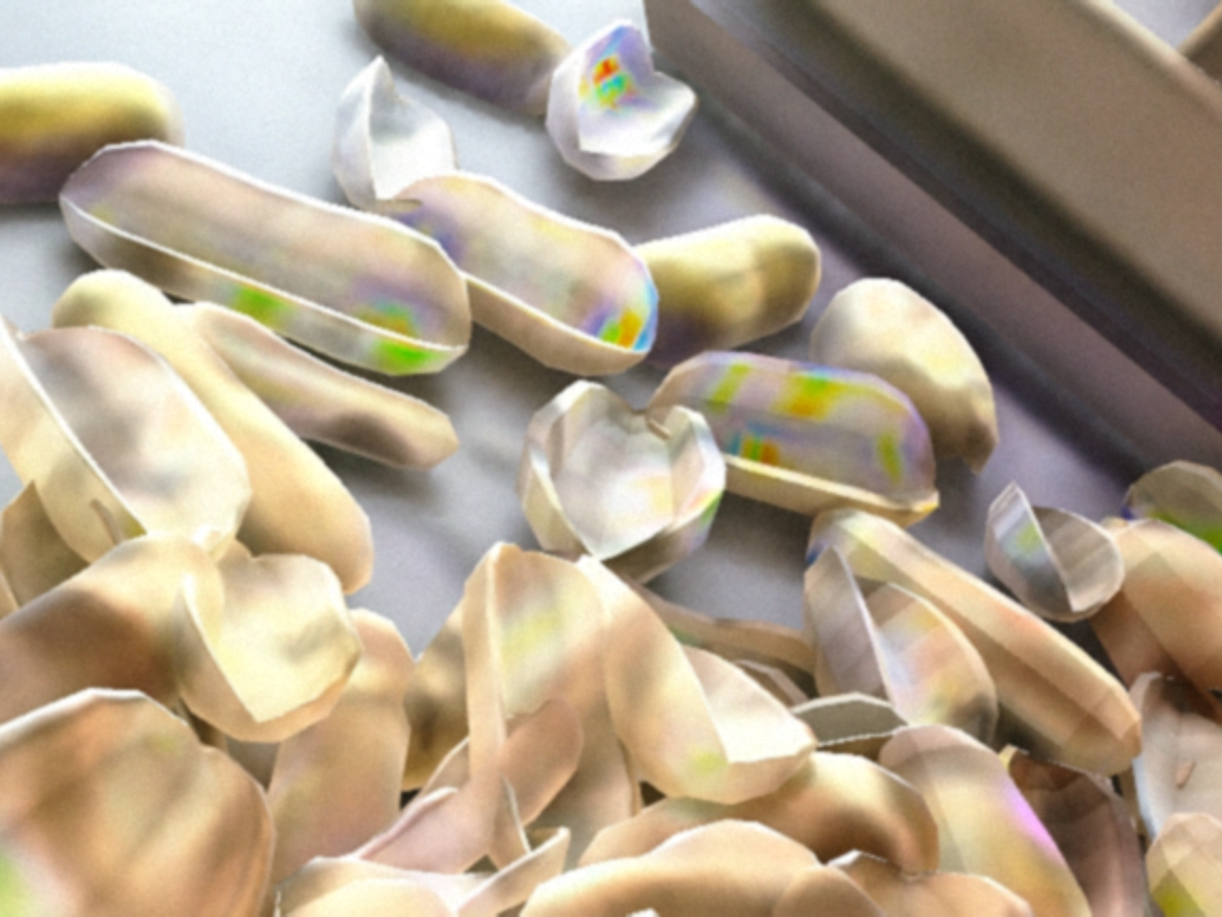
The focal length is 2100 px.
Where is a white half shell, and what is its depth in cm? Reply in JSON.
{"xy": [616, 85], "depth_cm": 28.6}
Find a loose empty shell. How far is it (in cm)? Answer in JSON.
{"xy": [508, 249], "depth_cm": 23.3}
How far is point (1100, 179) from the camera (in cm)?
26.8
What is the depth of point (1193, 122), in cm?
27.0
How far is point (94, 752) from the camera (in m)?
0.127
